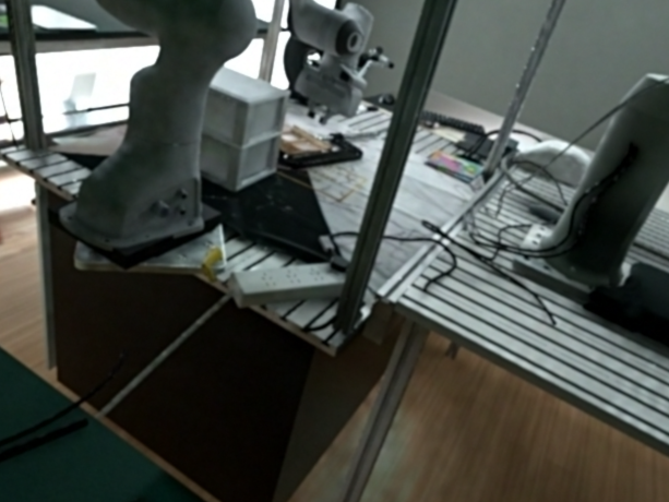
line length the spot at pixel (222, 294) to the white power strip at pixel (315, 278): 20.2 cm
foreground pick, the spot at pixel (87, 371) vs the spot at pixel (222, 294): The spot at pixel (222, 294)
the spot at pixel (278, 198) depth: 116.4 cm
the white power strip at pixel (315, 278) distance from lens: 88.5 cm
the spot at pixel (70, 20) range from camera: 186.9 cm
